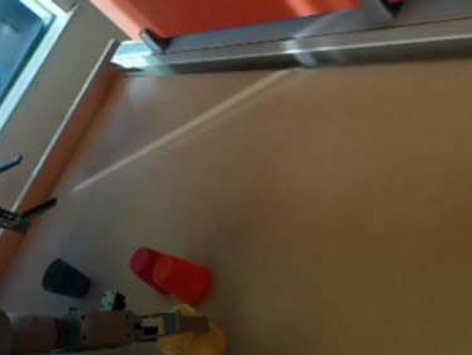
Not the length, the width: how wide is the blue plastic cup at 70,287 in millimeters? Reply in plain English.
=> Close to 67 millimetres.
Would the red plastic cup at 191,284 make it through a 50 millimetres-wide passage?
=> No.
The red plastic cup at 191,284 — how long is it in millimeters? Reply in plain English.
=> About 103 millimetres.
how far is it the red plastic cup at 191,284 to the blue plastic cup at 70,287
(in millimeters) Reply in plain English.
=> Somewhere around 371 millimetres.
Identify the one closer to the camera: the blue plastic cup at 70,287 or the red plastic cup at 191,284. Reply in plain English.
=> The red plastic cup is closest.
